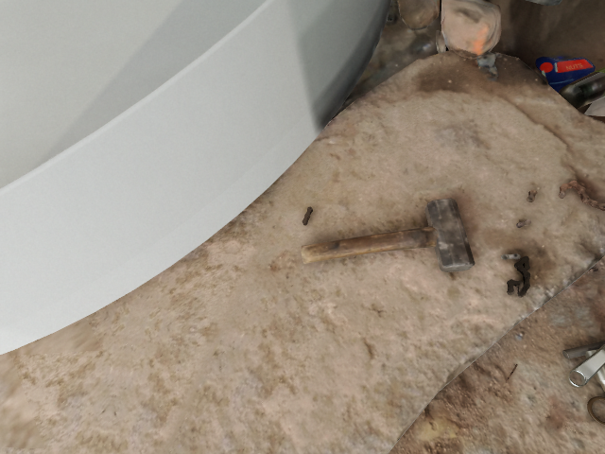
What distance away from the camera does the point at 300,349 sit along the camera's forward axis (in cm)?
52.0

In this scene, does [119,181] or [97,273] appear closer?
[119,181]

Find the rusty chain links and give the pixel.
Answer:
(580, 188)

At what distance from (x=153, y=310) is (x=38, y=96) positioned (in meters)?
0.683

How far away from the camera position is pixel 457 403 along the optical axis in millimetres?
483

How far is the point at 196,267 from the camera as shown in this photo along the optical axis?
609 millimetres

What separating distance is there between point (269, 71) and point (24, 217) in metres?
0.340

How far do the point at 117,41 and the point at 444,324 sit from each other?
40.49 inches

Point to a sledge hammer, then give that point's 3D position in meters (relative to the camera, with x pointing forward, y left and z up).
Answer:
[444, 238], at (0.503, -0.203, -0.017)

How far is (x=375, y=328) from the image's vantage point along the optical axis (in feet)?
1.673

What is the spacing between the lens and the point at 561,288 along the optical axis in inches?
19.46

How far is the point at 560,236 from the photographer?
1.695 ft

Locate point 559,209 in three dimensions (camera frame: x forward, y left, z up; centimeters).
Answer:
(53.0, -38.6, 2.6)

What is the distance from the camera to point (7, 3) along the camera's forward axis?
114.4 centimetres

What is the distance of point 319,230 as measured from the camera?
59.2 cm

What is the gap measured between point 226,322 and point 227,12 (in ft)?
2.560

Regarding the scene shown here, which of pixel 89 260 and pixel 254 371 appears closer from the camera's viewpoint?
pixel 89 260

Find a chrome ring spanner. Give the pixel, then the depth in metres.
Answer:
[595,362], 0.458 metres

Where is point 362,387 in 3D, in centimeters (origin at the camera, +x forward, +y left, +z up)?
(48.3, -8.2, -21.9)

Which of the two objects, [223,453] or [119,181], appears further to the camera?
[223,453]
